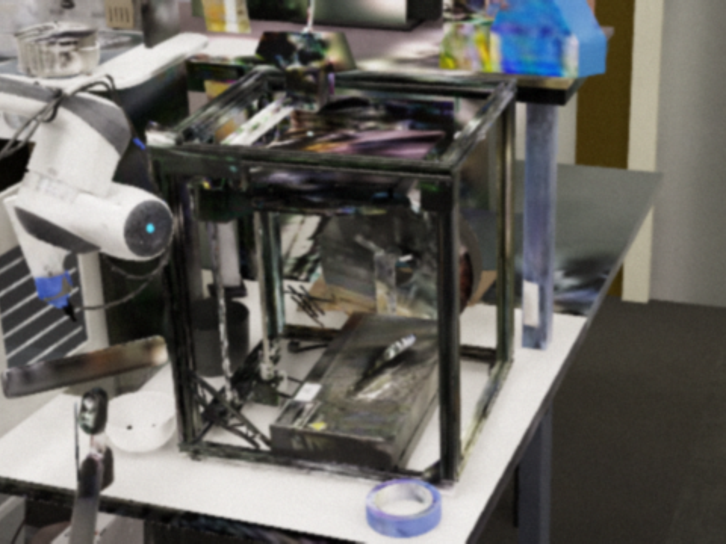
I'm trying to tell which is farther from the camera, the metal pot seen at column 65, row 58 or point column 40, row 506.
point column 40, row 506
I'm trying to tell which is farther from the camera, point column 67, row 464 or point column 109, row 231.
point column 67, row 464
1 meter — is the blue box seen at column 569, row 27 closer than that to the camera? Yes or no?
No.
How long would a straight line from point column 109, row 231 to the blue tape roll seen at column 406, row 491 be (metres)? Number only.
0.57
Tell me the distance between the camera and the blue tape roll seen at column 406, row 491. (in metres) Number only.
2.01
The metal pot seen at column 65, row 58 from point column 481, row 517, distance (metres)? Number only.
0.86
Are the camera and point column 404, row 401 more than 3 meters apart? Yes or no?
No.
